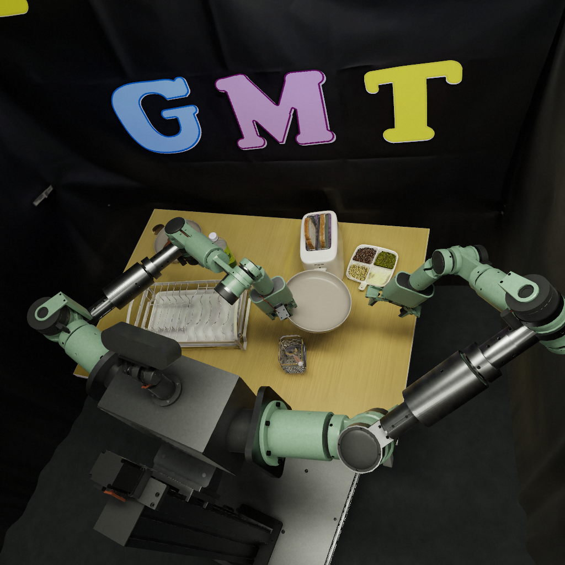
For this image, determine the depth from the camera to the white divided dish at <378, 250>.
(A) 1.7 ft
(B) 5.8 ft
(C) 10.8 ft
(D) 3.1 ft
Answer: (B) 5.8 ft
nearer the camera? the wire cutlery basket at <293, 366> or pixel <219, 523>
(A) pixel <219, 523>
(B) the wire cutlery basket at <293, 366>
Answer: (A) pixel <219, 523>
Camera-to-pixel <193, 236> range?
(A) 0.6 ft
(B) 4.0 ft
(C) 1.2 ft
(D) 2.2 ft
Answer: (B) 4.0 ft
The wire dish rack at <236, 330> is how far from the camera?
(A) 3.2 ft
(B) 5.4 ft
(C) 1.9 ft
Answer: (B) 5.4 ft
